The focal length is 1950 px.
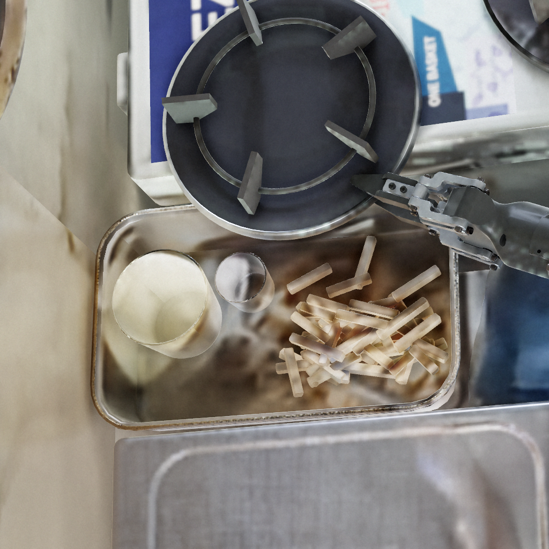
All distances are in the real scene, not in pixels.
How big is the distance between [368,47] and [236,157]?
134 mm

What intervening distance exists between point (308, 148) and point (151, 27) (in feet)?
0.59

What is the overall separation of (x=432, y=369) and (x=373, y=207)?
0.474 ft

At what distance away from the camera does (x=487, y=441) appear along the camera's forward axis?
137.7cm

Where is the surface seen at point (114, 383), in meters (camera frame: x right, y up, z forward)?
(-0.128, -0.087, 1.561)

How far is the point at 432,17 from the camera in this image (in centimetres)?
152.1

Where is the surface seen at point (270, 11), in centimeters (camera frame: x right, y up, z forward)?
(-0.3, 20.9, 155.1)

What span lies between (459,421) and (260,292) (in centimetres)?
23.5

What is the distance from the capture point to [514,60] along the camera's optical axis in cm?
149.0

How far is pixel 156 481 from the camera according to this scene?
1.44 metres

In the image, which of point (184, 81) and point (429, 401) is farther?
point (184, 81)

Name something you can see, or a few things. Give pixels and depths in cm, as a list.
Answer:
- fries [341,345]: 152.3 cm
- pale yellow container [149,302]: 159.1 cm
- stove grate [340,43]: 148.9 cm
- small cup [241,276]: 159.5 cm

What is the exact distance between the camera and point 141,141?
1.56 metres

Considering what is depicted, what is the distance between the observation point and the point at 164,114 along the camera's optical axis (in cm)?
155.1

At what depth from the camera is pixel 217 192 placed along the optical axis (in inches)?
59.67

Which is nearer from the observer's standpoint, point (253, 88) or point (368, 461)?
point (368, 461)

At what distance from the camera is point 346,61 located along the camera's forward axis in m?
1.53
